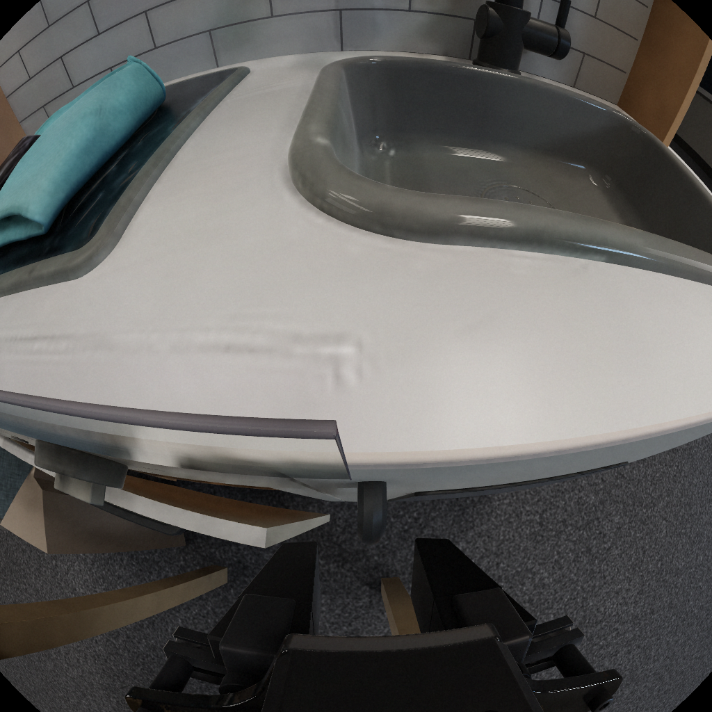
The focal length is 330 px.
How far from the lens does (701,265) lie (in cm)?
6.5

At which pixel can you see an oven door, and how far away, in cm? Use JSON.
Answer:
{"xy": [204, 519], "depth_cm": 13.0}

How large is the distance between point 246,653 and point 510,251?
0.104 meters

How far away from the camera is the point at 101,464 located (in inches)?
3.58

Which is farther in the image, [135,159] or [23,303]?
[135,159]

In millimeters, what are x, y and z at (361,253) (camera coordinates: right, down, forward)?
(1, -22, 69)

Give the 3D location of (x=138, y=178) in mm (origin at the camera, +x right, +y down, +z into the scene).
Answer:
(-75, -61, 84)

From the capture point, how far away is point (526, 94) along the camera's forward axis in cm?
14.9

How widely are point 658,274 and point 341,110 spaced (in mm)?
132

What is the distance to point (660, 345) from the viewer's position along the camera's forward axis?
0.190 feet

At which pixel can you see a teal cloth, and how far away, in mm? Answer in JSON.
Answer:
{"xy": [81, 129], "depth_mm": 73}

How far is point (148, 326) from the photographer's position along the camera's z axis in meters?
0.061

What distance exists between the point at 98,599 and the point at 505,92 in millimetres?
535

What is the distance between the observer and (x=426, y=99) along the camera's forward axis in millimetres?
162

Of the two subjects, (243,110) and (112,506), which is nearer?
(243,110)

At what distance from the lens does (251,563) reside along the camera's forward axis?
1.550 ft

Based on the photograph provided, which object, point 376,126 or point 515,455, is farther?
point 376,126

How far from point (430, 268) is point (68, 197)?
0.424 feet

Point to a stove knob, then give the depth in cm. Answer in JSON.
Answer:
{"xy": [92, 478], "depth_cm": 8.7}

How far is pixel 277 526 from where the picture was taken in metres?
0.148
